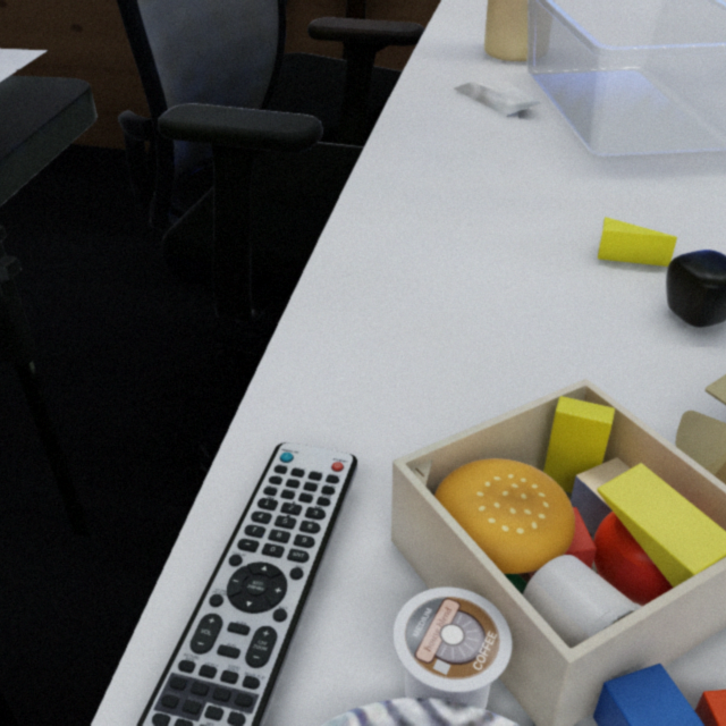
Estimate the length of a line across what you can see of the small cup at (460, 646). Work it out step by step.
True size ≈ 5.1 cm
Edges: (392, 636), (511, 654)
Size in pixels = sqrt((511 - 392)^2 + (654 - 636)^2) = 120 px
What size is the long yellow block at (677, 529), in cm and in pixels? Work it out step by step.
True size ≈ 6.1 cm
Edges: (629, 468), (707, 567)
Size in pixels = sqrt((707 - 629)^2 + (567 - 468)^2) = 126 px
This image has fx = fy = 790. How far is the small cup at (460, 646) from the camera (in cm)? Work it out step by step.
Depth = focal length * true size / size in pixels = 790 * 5.1 / 120 = 33.6 cm
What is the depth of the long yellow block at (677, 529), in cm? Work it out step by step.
Depth = focal length * true size / size in pixels = 790 * 6.1 / 126 = 38.2 cm
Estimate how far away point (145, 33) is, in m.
1.027
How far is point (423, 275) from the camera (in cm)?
66.7
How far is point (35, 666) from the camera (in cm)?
120.7
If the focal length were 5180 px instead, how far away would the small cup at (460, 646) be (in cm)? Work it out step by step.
Depth = focal length * true size / size in pixels = 5180 * 5.1 / 120 = 220.1 cm
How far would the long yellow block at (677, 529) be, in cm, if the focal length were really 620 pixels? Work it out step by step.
Depth = focal length * true size / size in pixels = 620 * 6.1 / 126 = 30.0 cm
